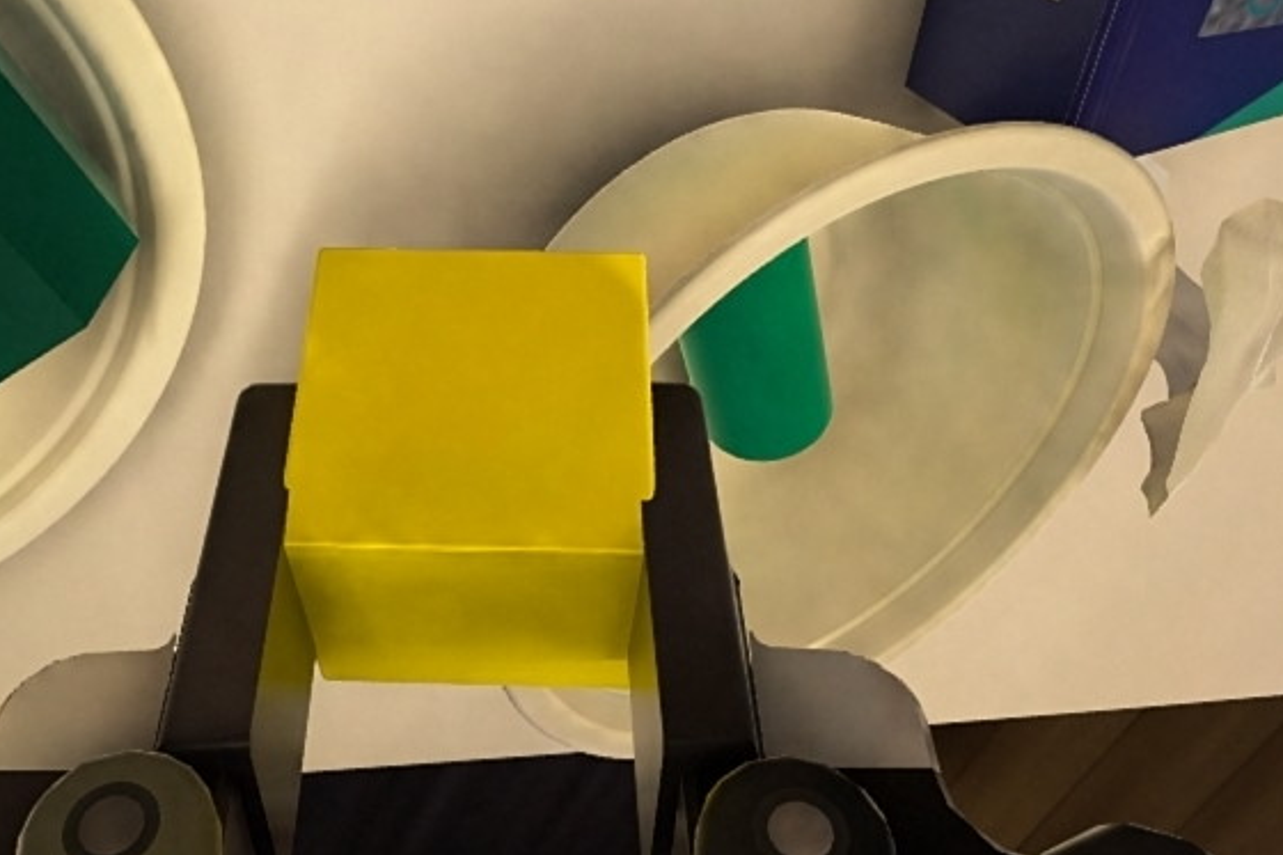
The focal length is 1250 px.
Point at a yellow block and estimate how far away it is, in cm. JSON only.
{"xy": [454, 370], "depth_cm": 10.7}
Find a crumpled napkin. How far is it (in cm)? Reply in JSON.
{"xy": [1263, 287], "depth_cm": 23.9}
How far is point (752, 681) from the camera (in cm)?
9.0
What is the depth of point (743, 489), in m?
0.31
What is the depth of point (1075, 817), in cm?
176.8
